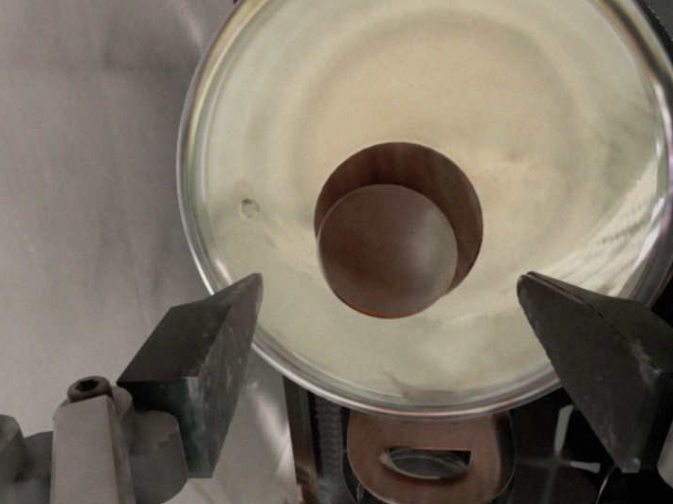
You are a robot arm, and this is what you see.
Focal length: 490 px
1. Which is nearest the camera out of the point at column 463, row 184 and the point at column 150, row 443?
the point at column 150, row 443
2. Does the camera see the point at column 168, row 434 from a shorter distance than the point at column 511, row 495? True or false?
true
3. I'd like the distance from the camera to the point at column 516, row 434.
382 millimetres
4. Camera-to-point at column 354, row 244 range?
157 millimetres
